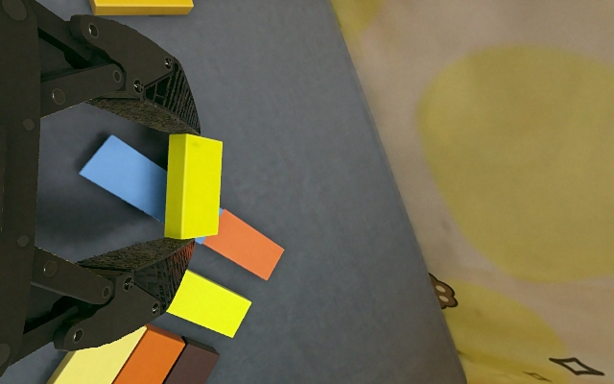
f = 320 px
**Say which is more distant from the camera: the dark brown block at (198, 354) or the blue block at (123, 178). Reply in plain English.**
The dark brown block is the farther one.

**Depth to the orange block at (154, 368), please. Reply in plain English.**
Depth: 208 mm.

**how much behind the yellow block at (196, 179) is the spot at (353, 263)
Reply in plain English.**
The gap is 152 mm.

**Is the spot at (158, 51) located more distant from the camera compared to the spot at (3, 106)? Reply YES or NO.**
YES

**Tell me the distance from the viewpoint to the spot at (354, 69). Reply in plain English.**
Estimated at 322 mm.

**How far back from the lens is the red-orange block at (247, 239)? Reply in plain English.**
Its depth is about 244 mm.

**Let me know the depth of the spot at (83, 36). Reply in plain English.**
Estimated at 94 mm.

